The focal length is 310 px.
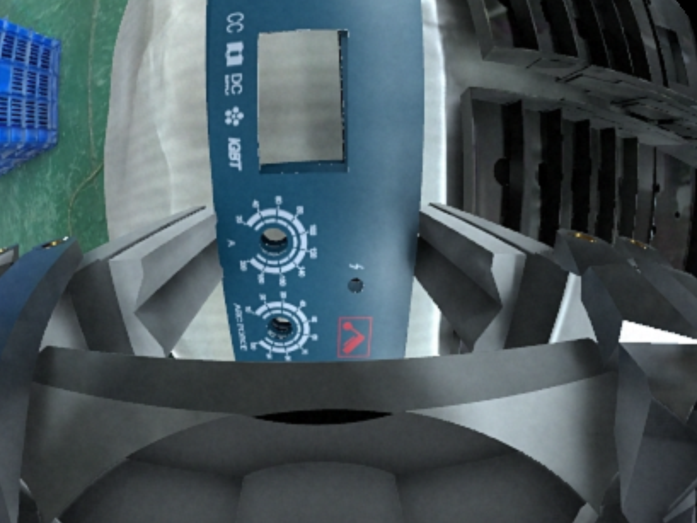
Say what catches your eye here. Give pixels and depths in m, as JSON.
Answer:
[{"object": "black casing", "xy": [491, 147], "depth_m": 0.137}, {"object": "blue plastic crate", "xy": [4, 143], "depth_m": 0.473}]

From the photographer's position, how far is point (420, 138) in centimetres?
8.5

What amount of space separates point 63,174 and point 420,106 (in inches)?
49.33

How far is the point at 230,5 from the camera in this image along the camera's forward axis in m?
0.07

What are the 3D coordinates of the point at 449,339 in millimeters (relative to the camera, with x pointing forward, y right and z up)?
(169, 59, -44)

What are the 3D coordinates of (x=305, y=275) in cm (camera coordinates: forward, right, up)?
(9.6, -1.3, -0.4)

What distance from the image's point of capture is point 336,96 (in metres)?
0.13

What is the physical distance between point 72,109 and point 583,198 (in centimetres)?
132.4

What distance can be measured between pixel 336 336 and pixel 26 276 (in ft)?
0.30

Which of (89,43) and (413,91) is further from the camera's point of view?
(89,43)

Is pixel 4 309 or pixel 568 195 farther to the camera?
pixel 568 195

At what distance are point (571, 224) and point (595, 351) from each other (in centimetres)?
18.3

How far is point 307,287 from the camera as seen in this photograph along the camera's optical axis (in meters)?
0.10

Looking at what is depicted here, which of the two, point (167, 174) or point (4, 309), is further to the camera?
point (167, 174)

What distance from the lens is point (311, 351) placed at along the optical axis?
0.347ft

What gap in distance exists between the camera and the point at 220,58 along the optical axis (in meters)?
0.07

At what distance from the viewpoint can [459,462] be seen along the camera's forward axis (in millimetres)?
18

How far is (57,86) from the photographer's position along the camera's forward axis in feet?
2.11
